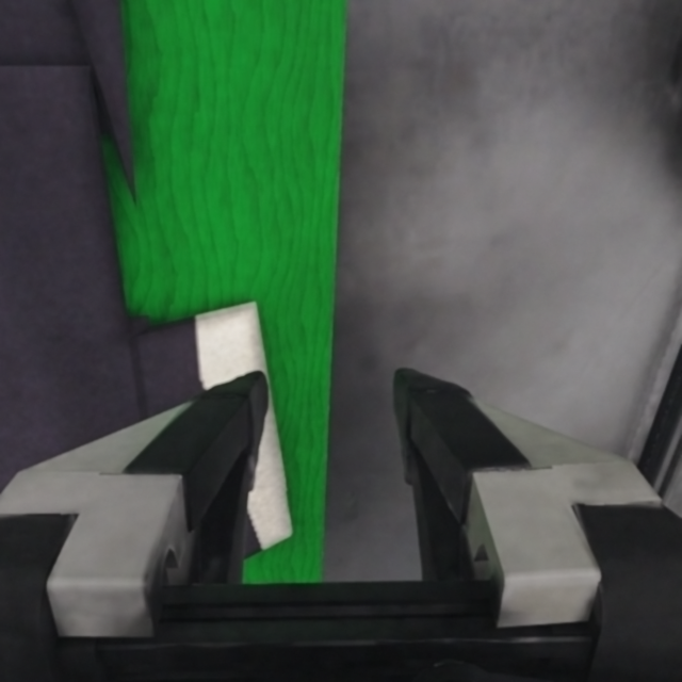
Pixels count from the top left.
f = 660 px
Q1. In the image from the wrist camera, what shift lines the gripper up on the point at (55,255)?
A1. Left 7.8 centimetres; up 2.3 centimetres

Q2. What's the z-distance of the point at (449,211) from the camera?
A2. Approximately 30.7 centimetres

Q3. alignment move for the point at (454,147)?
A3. Right 5.5 centimetres; up 2.7 centimetres

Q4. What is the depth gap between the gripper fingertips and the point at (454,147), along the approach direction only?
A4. Approximately 15.0 centimetres

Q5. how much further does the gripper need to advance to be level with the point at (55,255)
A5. Approximately 3.2 centimetres

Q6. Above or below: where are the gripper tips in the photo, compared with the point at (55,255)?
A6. Below

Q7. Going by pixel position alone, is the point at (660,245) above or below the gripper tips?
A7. Above

